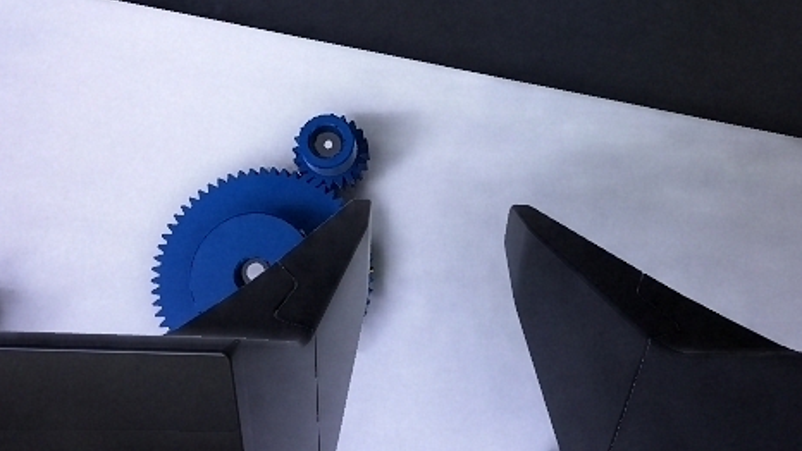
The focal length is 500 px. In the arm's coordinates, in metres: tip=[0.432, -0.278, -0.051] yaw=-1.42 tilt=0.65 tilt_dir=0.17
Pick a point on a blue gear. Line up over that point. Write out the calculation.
Blue gear: pixel (336, 167)
Going straight down, the gripper lands at: (424, 239)
Gap right in the image ≈ -0.027 m
Gap up in the image ≈ 0.017 m
Image right, in the arm's axes = (cos(yaw), sin(yaw)) = (cos(-1.42), sin(-1.42)) = (0.150, -0.989)
Image up, in the arm's axes = (-sin(yaw), cos(yaw)) = (0.989, 0.150)
Move = gap right * image right + gap up * image up = -0.027 * (0.150, -0.989) + 0.017 * (0.989, 0.150) = (0.013, 0.029) m
New position = tip + move = (0.432, -0.278) + (0.013, 0.029) = (0.445, -0.249) m
Distance to move = sqrt(0.013^2 + 0.029^2) = 0.032 m
Lined up before moving (within 0.02 m)? 0.032 >= 0.02, so no
